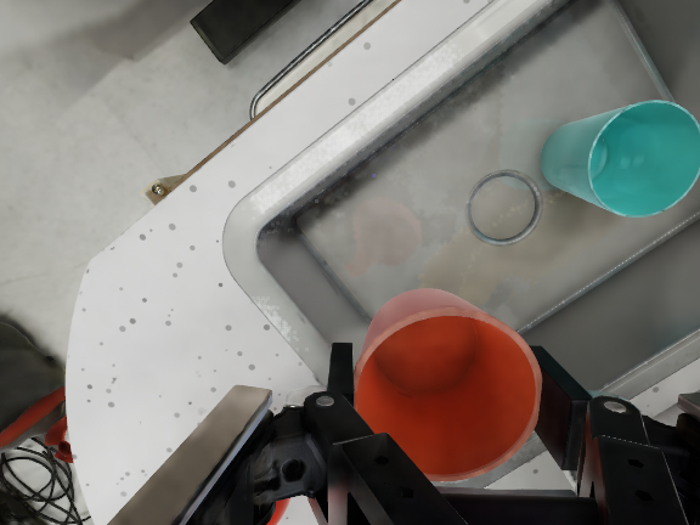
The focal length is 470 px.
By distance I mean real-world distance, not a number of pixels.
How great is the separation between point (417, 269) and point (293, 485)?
0.598 feet

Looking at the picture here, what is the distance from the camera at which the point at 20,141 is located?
0.730 m

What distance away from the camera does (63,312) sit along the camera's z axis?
2.634 feet

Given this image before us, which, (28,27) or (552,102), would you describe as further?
(28,27)

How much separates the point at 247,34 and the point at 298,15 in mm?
97

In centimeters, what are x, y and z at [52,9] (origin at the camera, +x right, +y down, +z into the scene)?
(-44.4, -37.8, 68.3)

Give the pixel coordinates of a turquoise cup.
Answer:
(605, 165)

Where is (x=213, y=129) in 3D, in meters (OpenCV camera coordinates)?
(-0.217, -0.210, 0.730)

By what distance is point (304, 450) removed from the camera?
112 millimetres

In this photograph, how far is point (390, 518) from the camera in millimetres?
73

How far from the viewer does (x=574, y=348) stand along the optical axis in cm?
25.5

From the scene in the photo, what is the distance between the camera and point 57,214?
76.0cm

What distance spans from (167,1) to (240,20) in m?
0.139

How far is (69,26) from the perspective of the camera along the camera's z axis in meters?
0.690

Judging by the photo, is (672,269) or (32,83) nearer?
(672,269)

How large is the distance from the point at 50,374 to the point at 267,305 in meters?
0.730

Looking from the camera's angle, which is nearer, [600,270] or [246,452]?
[246,452]

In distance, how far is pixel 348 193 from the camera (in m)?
0.268
